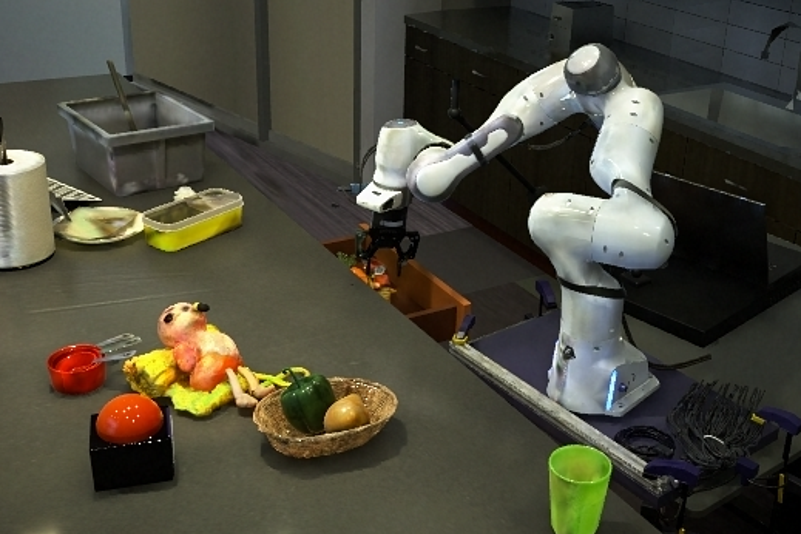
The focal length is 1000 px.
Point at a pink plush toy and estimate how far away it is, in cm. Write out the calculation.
Position in the image: (216, 352)
Opposite edges: (189, 375), (232, 340)
Size in the image = √((232 - 189)² + (375 - 340)²) = 55 px
True size ≈ 8.8 cm
Distance = focal length × true size / size in the image = 1000 × 8.8 / 55 = 160.0 cm
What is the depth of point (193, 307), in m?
1.69
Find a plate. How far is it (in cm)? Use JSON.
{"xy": [127, 229], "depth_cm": 227.8}
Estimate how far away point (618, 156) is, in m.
1.75
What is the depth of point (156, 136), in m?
2.45
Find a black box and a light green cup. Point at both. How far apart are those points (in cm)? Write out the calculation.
Black box: pixel (124, 452), depth ≈ 142.3 cm
Light green cup: pixel (573, 522), depth ≈ 137.2 cm
Offset in the image plane ≈ 64.0 cm
Depth offset = 142.3 - 137.2 = 5.1 cm
Total distance = √(offset in the image plane² + depth offset²) = √(64.0² + 5.1²) = 64.2 cm
